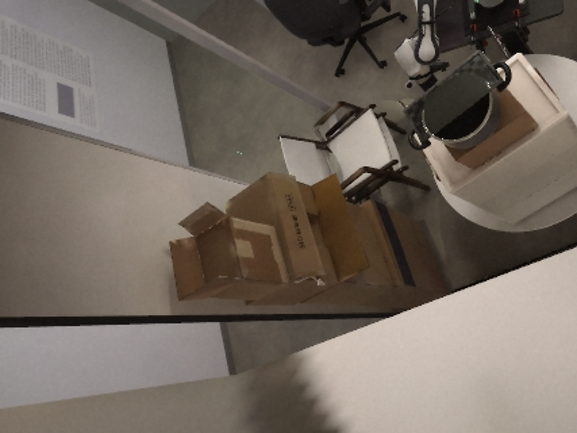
[request] How much distance lies between the carton at x=243, y=269 and the spot at x=189, y=291, point to point?
[reply] Close to 0.23 meters.
[request] What's the spatial distance between the chair at x=368, y=140 and the dark flat tray at x=470, y=81?
[reply] Somewhere around 1.74 meters.
[request] Tell me the distance from the camera to the chair at x=368, y=140.
[reply] It's about 3.27 meters away.
[request] The spot at x=23, y=202 is how far from the spot at x=95, y=169?
[reply] About 0.34 meters, straight-line.
[request] The spot at x=2, y=157 to the spot at x=10, y=181, how far?
[reply] I get 0.09 meters.
[request] please estimate depth for the carton at x=243, y=269
[reply] Roughly 1.93 meters.
[request] What depth would a depth sensor at the camera report for the dark flat tray at x=470, y=81?
[reply] 1.53 meters.
